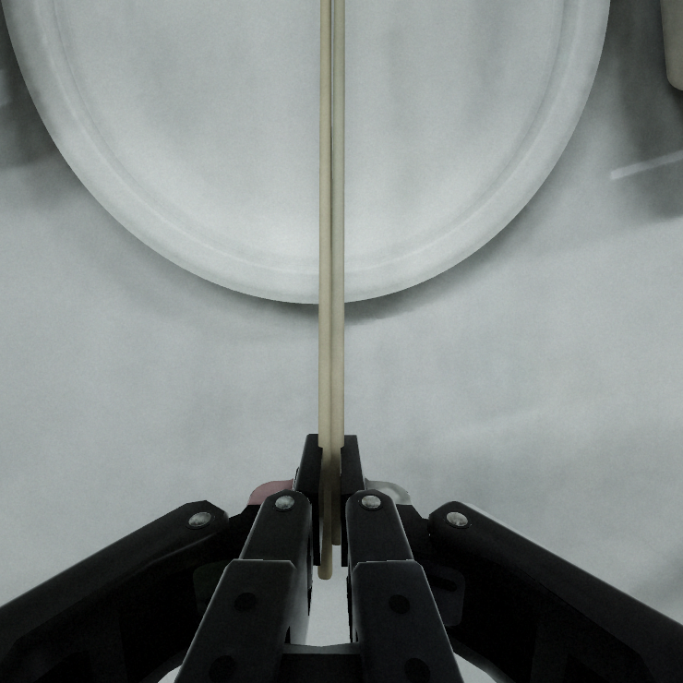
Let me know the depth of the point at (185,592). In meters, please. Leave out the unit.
0.073
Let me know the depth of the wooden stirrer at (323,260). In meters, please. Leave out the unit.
0.113
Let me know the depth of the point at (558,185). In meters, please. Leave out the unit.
0.167
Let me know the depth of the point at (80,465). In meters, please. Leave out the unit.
0.181
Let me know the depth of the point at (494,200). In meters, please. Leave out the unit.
0.145
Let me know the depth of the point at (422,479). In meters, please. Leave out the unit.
0.195
